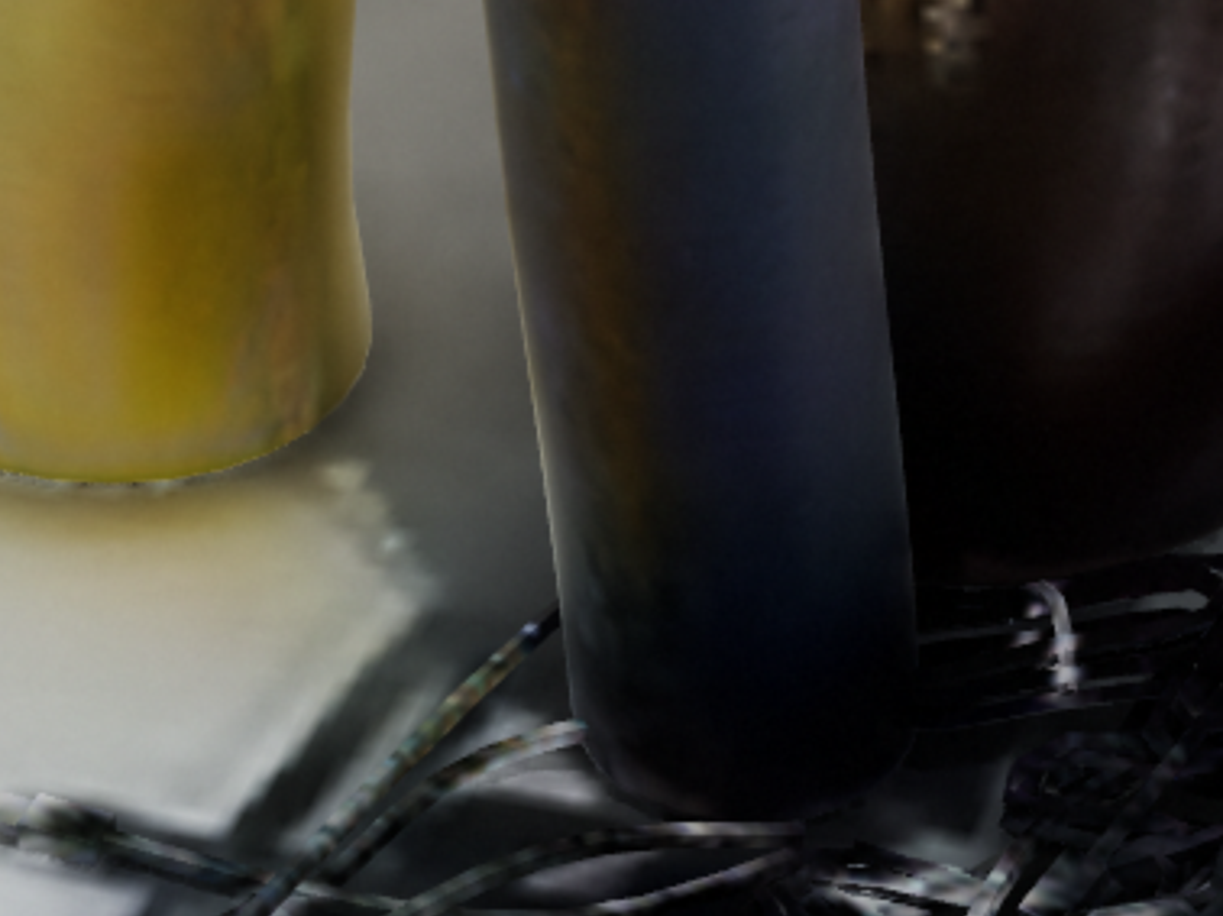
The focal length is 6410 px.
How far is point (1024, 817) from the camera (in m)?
1.043
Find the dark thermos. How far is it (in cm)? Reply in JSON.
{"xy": [706, 341], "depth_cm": 101.1}
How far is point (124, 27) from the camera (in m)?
1.085
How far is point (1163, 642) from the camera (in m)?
1.070
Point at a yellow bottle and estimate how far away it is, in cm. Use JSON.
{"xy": [85, 1], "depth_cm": 108.1}
